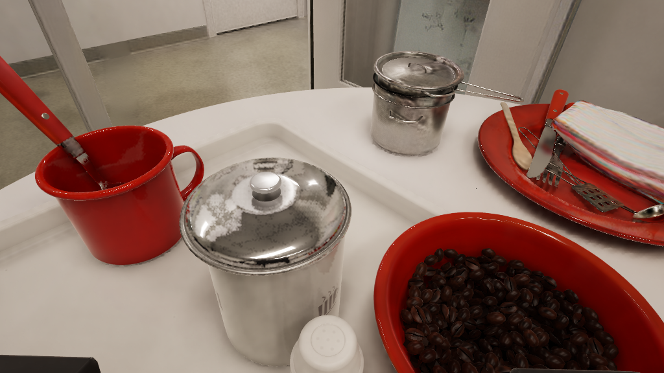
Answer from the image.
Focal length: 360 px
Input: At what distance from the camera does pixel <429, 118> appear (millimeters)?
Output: Roughly 401 millimetres from the viewpoint.
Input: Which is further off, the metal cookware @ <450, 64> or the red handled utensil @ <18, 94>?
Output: The metal cookware, it's more distant.
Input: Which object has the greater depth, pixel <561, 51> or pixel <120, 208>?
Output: Pixel <561, 51>, by depth.
